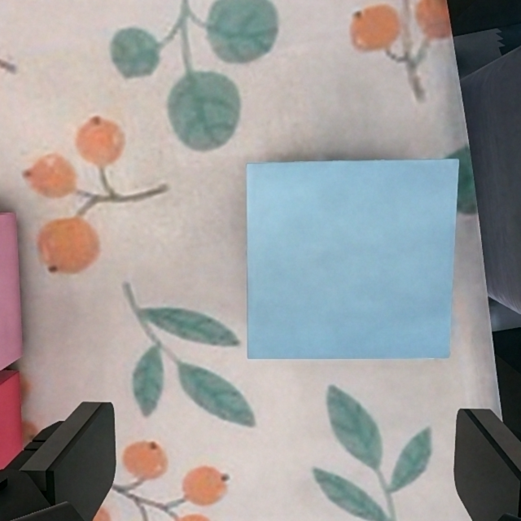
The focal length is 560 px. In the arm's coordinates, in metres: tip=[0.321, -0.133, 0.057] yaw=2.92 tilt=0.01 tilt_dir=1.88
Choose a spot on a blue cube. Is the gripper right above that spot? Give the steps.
Blue cube: at (359, 234)
Where the gripper would land: (282, 318)
Error right in the image ~ 0.025 m
Error up in the image ~ 0.048 m
Image right, in the arm's axes = (cos(yaw), sin(yaw)) = (cos(2.92), sin(2.92)) = (-0.976, 0.220)
Image up, in the arm's axes = (-sin(yaw), cos(yaw)) = (-0.220, -0.976)
Move = error right * image right + error up * image up = 0.025 * (-0.976, 0.220) + 0.048 * (-0.220, -0.976) = (-0.035, -0.041) m
Target = tip + move = (0.321, -0.133) + (-0.035, -0.041) = (0.286, -0.174) m
Length of the move = sqrt((-0.035)**2 + (-0.041)**2) = 0.054 m
Lined up (within 0.02 m)? 0.054 >= 0.02, so no
